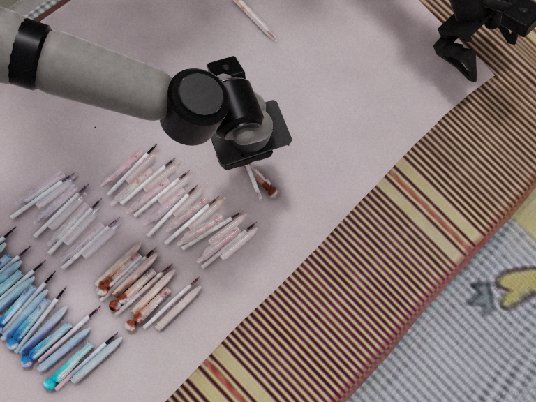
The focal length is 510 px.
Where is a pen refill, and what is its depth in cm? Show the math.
Position in the image: (139, 213)
Edges: (134, 216), (189, 170)
Apparent size = sqrt((189 - 134)**2 + (216 - 170)**2) = 72 px
Actual size ~ 11.0 cm
Depth = focal length * actual size / apparent size = 510 * 11.0 / 72 = 77.9 cm
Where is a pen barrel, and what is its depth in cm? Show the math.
Position in the image: (177, 308)
Edges: (157, 328), (200, 286)
Apparent size = sqrt((200 - 157)**2 + (328 - 286)**2) = 60 px
Actual size ~ 8.6 cm
Depth = focal length * actual size / apparent size = 510 * 8.6 / 60 = 73.1 cm
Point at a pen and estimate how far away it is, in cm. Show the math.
Position in the image: (250, 14)
Edges: (248, 11), (277, 40)
Apparent size = sqrt((277 - 248)**2 + (40 - 11)**2) = 41 px
Actual size ~ 6.9 cm
Depth = focal length * actual size / apparent size = 510 * 6.9 / 41 = 85.8 cm
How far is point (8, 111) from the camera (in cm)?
79.3
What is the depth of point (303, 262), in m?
0.796
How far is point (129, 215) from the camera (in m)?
0.781
